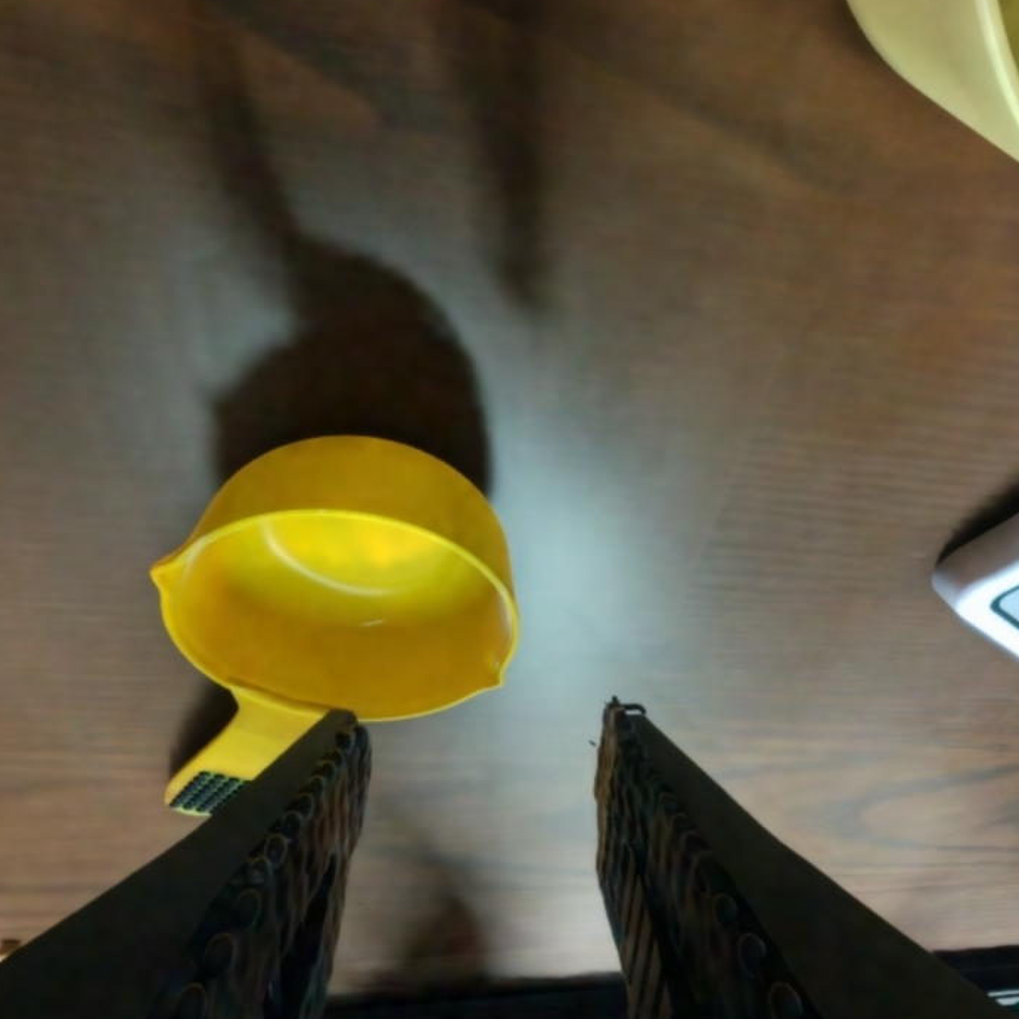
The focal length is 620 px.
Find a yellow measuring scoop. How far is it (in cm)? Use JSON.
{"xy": [406, 624], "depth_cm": 15.2}
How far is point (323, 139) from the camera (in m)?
0.099
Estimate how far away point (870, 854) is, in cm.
27.9
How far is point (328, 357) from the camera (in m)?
0.119
